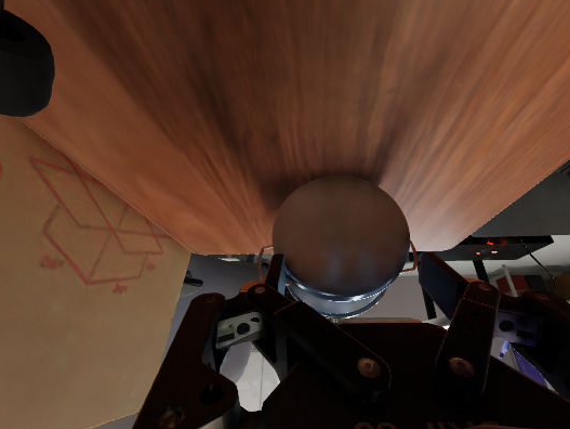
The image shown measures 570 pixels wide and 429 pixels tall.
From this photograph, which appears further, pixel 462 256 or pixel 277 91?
pixel 462 256

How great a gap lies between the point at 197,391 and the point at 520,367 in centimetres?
94.0

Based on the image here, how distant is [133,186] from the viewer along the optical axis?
212mm

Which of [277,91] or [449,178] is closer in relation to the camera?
[277,91]

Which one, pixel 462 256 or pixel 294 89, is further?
pixel 462 256

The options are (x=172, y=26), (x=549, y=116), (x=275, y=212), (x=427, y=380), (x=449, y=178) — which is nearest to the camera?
(x=427, y=380)

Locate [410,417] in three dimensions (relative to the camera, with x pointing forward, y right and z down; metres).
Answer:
(0.058, 0.031, 0.050)

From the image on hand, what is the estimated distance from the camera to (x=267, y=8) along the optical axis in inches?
3.82

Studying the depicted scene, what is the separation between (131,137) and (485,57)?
0.633 ft

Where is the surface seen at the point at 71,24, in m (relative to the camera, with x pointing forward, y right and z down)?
(0.109, -0.084, -0.076)

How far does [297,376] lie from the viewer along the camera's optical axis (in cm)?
7.2

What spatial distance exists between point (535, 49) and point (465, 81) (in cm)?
2.7

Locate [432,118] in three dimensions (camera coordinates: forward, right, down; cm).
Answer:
(13.4, 8.4, -5.4)

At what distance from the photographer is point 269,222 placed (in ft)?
0.848

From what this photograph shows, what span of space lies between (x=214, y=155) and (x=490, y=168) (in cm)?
19.5

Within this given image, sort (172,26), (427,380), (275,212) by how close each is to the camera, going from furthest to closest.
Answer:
(275,212), (172,26), (427,380)

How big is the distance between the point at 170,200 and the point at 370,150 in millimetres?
173

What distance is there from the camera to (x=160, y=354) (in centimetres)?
29.8

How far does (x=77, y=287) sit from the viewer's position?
203 millimetres

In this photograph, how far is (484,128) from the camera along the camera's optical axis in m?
0.137

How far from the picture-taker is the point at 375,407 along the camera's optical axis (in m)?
0.061

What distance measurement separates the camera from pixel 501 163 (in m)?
0.161

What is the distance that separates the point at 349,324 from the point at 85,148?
192 mm
